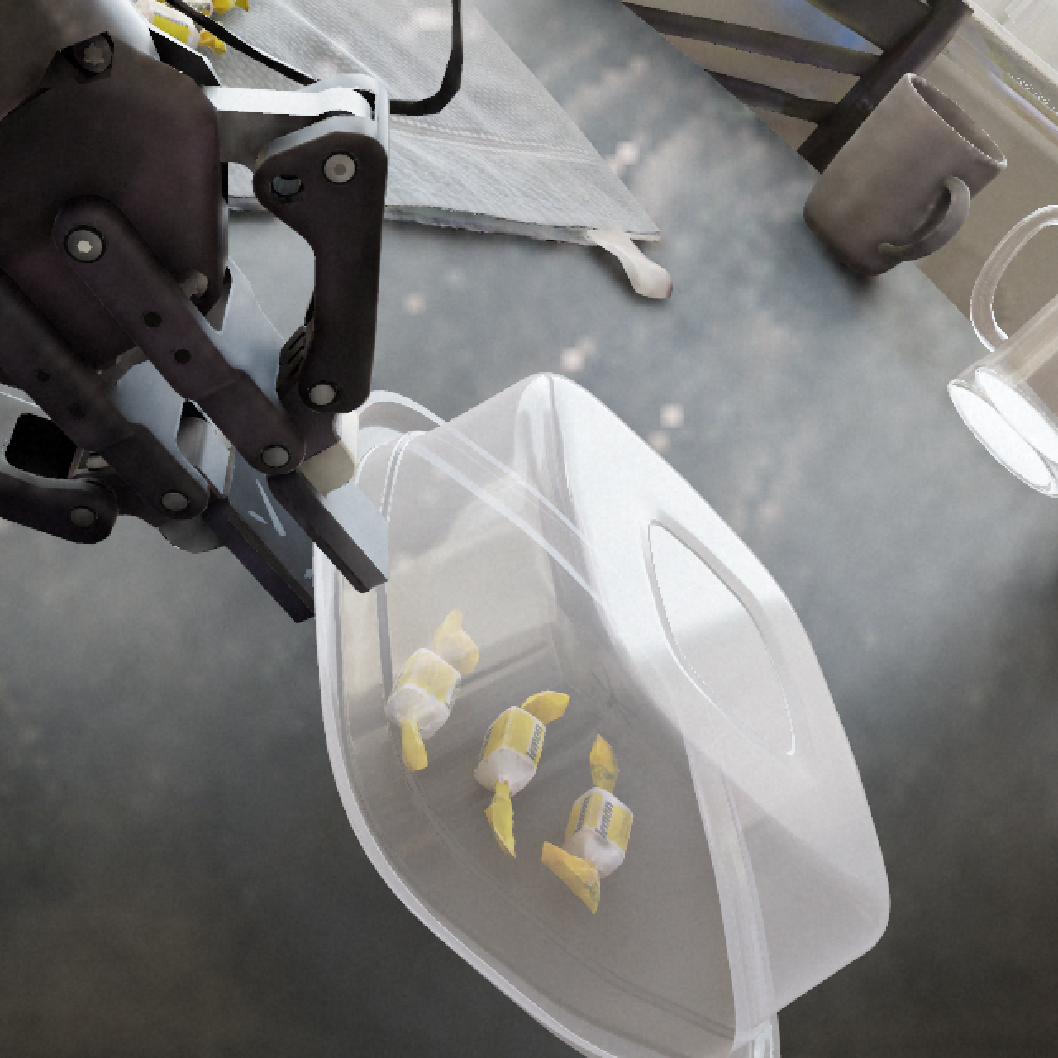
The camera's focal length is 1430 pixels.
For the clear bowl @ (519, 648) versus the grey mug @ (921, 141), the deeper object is the grey mug.
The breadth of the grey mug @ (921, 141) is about 13.3 cm.
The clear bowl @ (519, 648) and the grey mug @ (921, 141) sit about 71.2 cm from each other.
